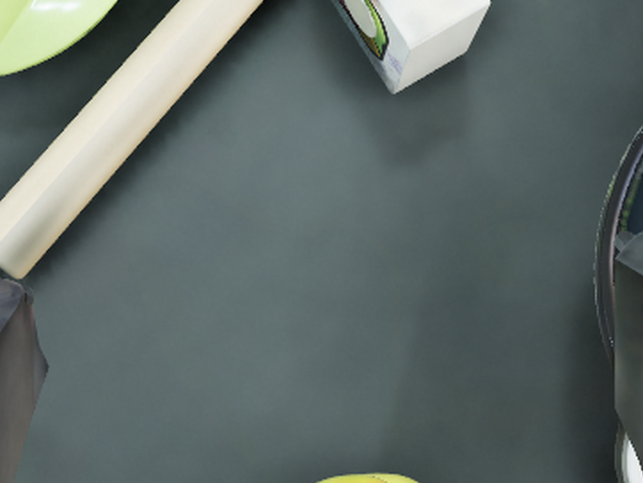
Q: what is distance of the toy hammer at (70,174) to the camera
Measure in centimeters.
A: 30.1 cm
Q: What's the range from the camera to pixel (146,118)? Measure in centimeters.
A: 30.6 cm
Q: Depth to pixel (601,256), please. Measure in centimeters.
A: 27.6 cm
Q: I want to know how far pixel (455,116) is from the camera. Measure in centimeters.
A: 32.5 cm
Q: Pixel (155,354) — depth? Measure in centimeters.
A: 31.1 cm
